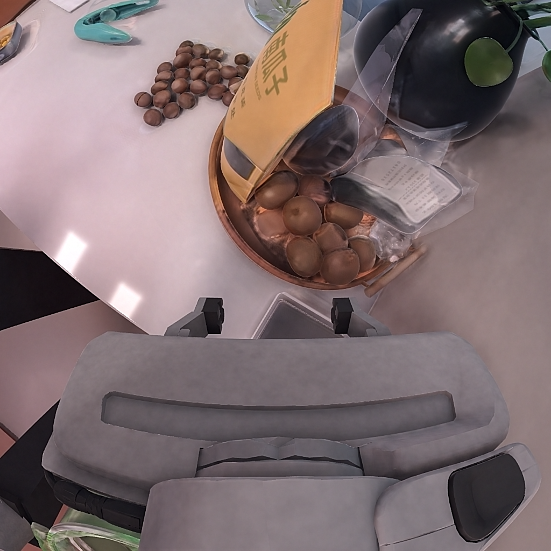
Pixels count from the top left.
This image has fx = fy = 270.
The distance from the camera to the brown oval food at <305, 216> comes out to 0.282 m.
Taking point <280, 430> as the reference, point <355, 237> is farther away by 0.234 m.
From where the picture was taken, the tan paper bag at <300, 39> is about 0.114 m away.
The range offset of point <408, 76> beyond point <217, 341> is 0.109 m.
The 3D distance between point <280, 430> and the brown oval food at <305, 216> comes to 0.229 m.
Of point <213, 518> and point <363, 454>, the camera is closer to point <213, 518>.
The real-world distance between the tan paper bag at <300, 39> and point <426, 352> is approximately 0.180 m.
